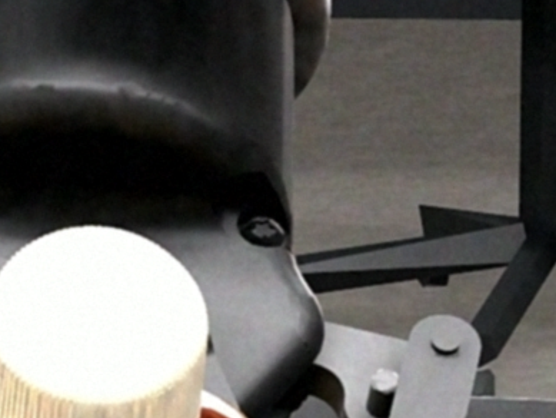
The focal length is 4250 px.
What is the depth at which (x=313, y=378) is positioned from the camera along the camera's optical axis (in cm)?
71.1

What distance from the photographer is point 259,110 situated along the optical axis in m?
0.72

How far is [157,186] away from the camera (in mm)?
711

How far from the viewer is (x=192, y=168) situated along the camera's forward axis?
70.8 cm

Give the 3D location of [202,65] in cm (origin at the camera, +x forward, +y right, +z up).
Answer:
(70.9, -1.3, 2.4)

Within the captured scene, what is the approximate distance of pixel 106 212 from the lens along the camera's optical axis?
0.71m

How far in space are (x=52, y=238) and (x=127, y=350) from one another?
2.1cm

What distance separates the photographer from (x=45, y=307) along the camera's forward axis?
0.57 m

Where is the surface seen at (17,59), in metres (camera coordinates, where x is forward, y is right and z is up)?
(0.702, -0.043, 0.025)

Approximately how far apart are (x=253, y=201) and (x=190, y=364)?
0.508 ft

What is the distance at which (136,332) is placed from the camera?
567mm

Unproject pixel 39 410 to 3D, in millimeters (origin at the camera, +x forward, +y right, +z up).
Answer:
(563, -32, -27)

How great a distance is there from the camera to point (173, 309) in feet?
1.87

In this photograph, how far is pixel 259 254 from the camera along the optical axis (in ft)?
2.34
